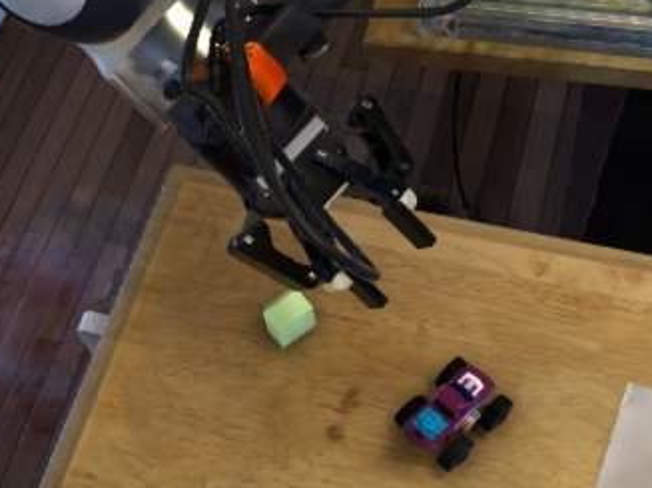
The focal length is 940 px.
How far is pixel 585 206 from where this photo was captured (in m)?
1.639

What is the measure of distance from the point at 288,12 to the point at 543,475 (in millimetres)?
358

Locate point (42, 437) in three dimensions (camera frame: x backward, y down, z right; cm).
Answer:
(-164.8, 34.9, -51.2)

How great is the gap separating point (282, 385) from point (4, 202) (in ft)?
4.542

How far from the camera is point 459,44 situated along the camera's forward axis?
90.0cm

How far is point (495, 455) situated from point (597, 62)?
1.310 ft

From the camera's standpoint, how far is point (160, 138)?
6.425 feet

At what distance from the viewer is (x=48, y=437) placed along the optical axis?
5.404 ft

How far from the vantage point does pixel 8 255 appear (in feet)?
6.055

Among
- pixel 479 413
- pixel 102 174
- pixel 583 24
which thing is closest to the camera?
pixel 479 413

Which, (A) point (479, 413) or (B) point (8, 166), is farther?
(B) point (8, 166)

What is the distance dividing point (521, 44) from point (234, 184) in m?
0.407

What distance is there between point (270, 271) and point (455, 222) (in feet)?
0.705

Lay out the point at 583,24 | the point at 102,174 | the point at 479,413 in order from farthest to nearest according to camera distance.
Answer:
the point at 102,174, the point at 583,24, the point at 479,413

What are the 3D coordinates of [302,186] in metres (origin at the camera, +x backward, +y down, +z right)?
(-0.439, -0.027, -0.012)

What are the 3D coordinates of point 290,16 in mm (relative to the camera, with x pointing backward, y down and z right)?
(-509, -122, -20)

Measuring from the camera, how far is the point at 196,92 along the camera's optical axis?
38.5 centimetres

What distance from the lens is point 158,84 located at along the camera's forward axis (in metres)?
0.554

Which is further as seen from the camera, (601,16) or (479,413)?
(601,16)

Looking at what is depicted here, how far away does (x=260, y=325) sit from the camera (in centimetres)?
72.0

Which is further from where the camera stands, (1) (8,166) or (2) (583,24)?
(1) (8,166)

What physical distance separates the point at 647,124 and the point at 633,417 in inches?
14.97

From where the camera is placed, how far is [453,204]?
1.822m
